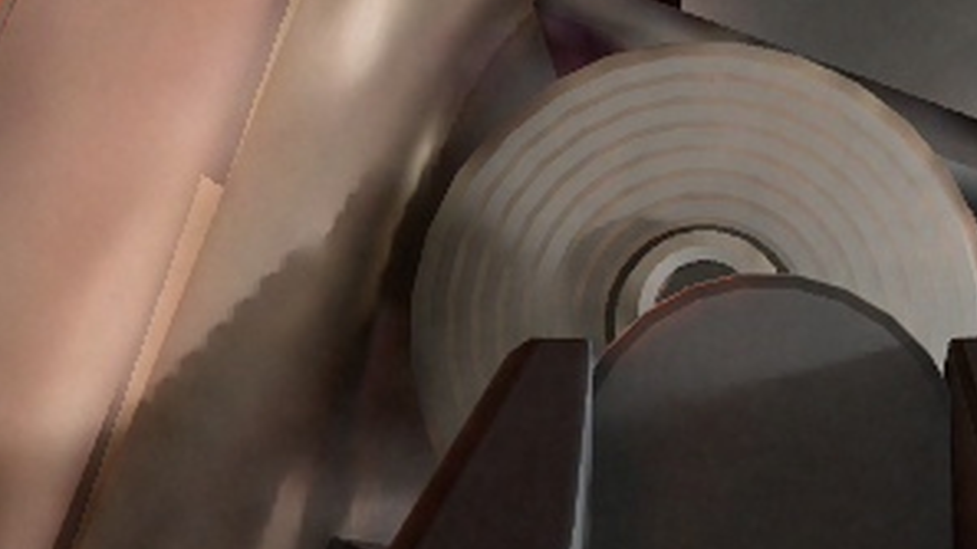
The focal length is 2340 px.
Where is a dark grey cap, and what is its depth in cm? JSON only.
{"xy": [801, 481], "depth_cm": 9.5}
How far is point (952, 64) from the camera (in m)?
0.17
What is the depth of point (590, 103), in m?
0.14
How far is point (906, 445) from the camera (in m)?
0.10
